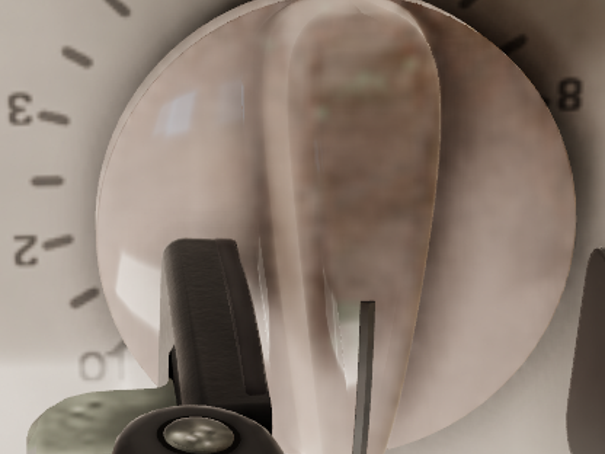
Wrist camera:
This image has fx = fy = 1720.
(1) distance from camera to the stove knob seen at x=362, y=181 in m? Answer in JSON.
Solution: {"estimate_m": 0.164}
(2) distance from camera to pixel x=554, y=114 in m? Answer in JSON.
Solution: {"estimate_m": 0.191}
(3) distance from camera to pixel x=173, y=124 in m? Answer in JSON.
Solution: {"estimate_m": 0.178}
